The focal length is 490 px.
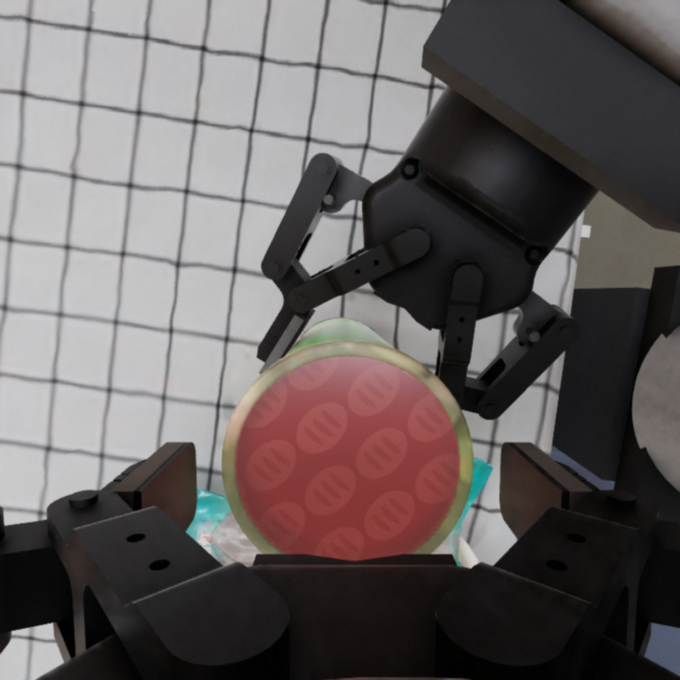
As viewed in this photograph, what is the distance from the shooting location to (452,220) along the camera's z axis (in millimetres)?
204

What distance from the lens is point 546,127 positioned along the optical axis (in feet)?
0.43

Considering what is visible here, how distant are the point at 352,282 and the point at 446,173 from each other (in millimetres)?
59

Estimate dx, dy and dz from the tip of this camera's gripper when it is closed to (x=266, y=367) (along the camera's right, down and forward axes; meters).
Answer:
(-0.038, -0.025, 0.093)

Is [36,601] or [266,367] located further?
[266,367]

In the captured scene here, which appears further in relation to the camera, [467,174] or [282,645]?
[467,174]

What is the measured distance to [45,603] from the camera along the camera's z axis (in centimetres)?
8.6

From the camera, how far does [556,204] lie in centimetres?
17.8

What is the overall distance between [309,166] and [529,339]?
4.75 inches

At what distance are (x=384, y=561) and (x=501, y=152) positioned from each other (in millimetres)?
146

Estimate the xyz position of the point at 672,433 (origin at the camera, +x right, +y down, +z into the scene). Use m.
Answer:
(0.205, 0.058, 0.302)

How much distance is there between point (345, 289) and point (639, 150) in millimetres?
117

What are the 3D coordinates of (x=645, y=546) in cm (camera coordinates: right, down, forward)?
(4.9, 3.3, 7.9)

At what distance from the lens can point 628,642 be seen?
0.07 meters

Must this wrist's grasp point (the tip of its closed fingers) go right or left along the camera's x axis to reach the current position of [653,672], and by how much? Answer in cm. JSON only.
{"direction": "right", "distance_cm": 3.1}

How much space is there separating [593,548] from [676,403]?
289mm

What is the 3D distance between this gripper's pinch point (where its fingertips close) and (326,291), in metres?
0.10

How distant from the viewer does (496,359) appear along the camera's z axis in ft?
0.79

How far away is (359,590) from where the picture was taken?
66 mm

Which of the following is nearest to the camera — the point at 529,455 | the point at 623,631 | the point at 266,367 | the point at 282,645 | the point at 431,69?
the point at 282,645

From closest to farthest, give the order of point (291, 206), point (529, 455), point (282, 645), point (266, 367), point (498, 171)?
point (282, 645) < point (529, 455) < point (498, 171) < point (291, 206) < point (266, 367)

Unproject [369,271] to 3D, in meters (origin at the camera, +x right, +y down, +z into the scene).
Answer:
(0.013, -0.029, 0.209)

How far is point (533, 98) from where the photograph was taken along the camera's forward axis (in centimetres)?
12.9

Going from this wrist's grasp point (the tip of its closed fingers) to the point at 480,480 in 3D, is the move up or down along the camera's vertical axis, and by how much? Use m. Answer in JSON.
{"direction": "down", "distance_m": 0.052}

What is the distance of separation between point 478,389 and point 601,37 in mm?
146

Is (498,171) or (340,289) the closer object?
(498,171)

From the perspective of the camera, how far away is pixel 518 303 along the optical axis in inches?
8.34
